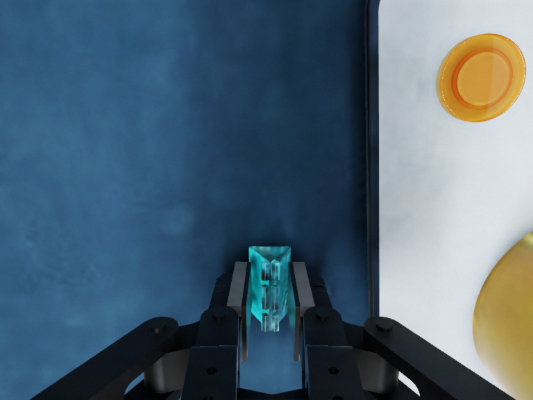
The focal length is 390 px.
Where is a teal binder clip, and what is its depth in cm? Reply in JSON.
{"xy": [261, 258], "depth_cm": 15.6}
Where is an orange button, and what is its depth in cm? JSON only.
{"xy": [479, 63], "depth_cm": 13.5}
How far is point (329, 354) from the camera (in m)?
0.099
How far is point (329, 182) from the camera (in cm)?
16.0
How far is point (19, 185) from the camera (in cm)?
16.0
